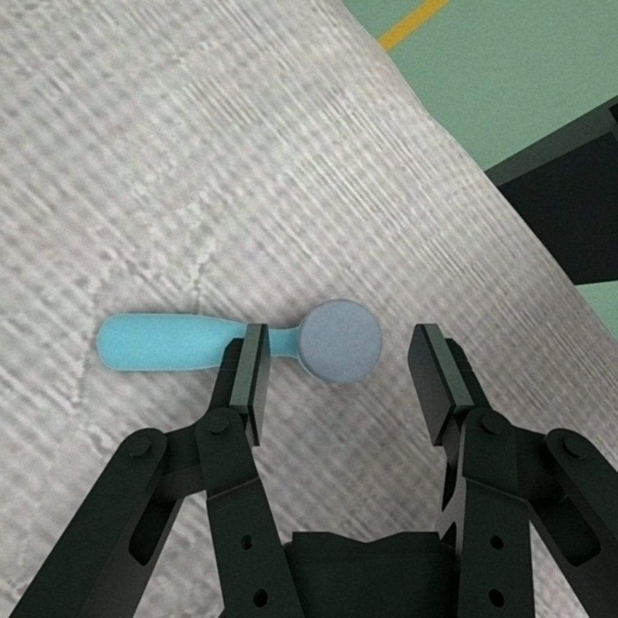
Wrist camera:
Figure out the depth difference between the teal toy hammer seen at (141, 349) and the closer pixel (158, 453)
2.5 inches
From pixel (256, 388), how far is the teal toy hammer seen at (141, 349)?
2.8 inches
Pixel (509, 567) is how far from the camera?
2.5 inches
